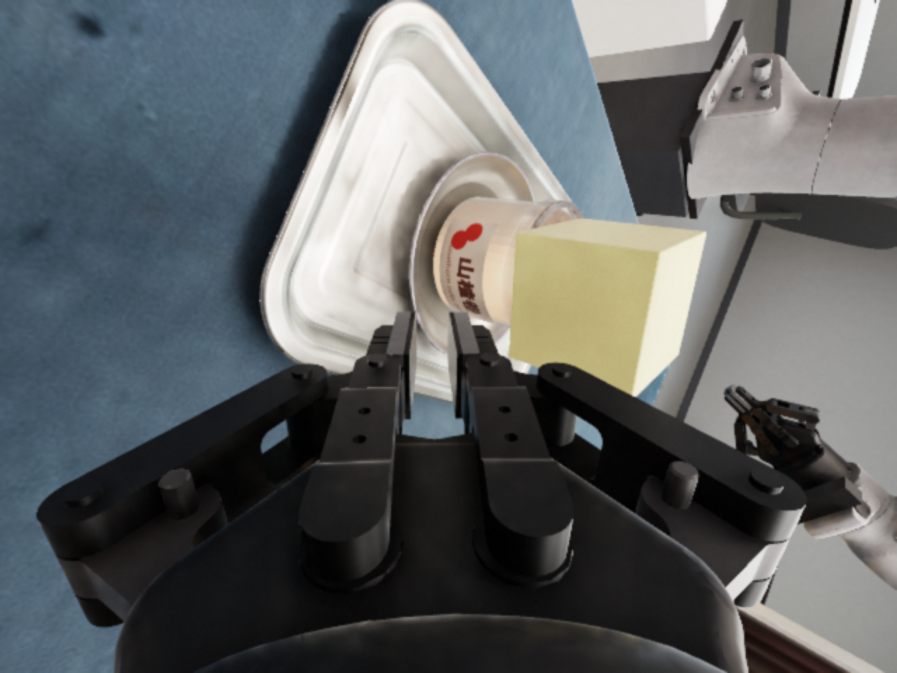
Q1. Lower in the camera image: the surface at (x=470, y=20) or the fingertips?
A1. The fingertips

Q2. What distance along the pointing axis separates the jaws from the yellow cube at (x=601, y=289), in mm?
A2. ~45 mm

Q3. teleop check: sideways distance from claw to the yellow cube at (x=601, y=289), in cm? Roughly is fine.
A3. Right by 8 cm

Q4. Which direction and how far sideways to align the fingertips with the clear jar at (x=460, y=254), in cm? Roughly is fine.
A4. Right by 2 cm

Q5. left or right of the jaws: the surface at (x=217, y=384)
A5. Left

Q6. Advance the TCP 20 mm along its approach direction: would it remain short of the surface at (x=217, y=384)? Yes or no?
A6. Yes

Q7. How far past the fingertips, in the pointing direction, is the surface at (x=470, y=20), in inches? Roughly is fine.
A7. ~7 in

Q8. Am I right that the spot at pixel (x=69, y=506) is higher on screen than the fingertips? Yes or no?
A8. No

